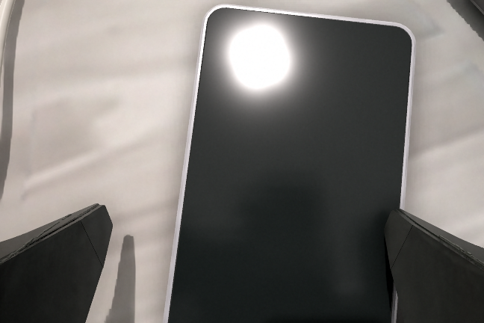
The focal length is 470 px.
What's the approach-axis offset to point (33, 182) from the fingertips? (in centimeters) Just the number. 2.3
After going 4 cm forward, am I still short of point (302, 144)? no
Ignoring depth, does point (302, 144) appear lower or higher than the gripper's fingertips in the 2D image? higher
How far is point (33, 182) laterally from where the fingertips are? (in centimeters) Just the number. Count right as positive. -7.9
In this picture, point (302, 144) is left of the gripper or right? right
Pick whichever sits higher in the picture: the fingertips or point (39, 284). the fingertips
